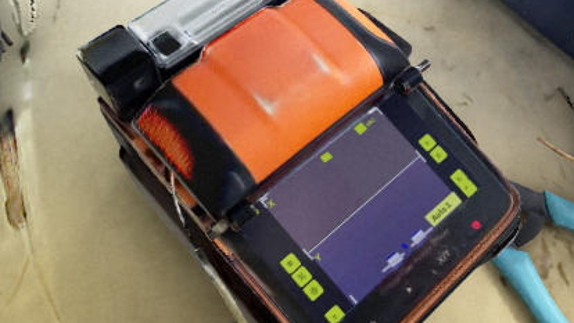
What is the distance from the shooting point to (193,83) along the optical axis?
0.721ft

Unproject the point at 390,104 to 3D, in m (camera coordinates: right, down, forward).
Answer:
(0.052, -0.028, 0.259)

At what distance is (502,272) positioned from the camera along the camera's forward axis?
305 millimetres

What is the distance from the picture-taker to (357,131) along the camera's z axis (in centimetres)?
25.2

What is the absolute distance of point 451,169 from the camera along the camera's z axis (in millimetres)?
254

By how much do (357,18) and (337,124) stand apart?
53mm

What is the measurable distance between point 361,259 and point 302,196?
39 mm

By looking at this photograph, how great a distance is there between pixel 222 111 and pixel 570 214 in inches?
9.24

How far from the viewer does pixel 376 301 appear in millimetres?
228

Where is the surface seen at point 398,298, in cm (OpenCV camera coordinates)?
(5.0, 6.2, 23.0)

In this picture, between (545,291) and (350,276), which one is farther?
(545,291)

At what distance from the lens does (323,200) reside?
238 mm

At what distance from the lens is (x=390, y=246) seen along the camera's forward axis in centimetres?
23.7

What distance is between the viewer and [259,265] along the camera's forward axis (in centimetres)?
22.5

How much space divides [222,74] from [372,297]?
118 mm

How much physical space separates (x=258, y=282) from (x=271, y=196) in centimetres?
3.9

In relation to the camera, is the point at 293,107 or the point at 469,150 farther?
the point at 469,150

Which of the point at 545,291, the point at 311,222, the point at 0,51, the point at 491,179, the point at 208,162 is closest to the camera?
the point at 208,162

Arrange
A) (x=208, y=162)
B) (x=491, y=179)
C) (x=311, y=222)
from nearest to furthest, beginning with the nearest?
(x=208, y=162) → (x=311, y=222) → (x=491, y=179)

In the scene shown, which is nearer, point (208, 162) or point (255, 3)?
point (208, 162)

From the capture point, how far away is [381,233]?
0.780 ft

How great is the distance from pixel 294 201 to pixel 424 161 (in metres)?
0.07

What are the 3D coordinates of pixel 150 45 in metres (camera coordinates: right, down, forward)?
(-0.059, -0.050, 0.224)
